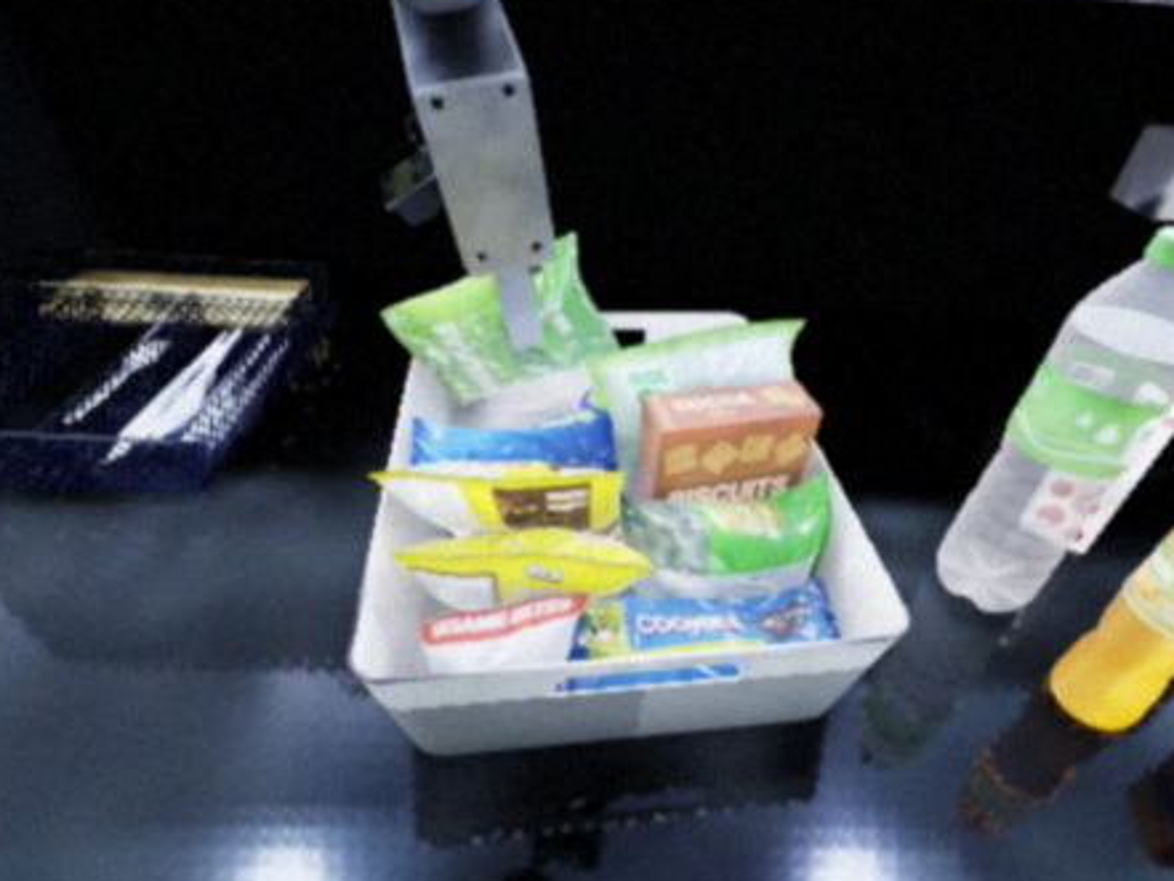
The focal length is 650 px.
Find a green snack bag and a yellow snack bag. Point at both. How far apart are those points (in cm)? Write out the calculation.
Green snack bag: at (706, 562), depth ≈ 33.7 cm
Yellow snack bag: at (528, 570), depth ≈ 31.0 cm
Gap in the image plane ≈ 8.7 cm
Depth gap = 33.7 - 31.0 = 2.7 cm
Straight-line distance = sqrt(gap in the image plane^2 + depth gap^2) = sqrt(8.7^2 + 2.7^2) = 9.1 cm
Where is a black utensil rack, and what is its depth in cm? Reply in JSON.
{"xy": [59, 365], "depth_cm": 55.7}
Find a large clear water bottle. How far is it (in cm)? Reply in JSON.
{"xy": [1058, 485], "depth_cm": 35.9}
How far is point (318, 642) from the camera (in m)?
0.379
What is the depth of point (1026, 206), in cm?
70.9
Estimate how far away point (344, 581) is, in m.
0.414
